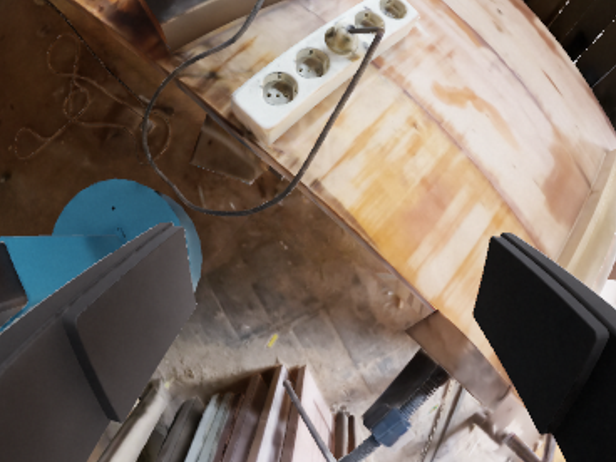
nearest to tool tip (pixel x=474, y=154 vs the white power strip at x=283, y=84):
The white power strip at x=283, y=84
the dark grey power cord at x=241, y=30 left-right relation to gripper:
Left
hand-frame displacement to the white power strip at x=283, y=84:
Left 0.054 m; up 0.078 m; forward 0.297 m
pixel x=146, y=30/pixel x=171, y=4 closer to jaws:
Pixel x=171, y=4
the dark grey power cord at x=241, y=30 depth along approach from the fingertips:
0.267 m
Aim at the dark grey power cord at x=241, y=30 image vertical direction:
Up
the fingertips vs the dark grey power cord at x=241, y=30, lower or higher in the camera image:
Lower
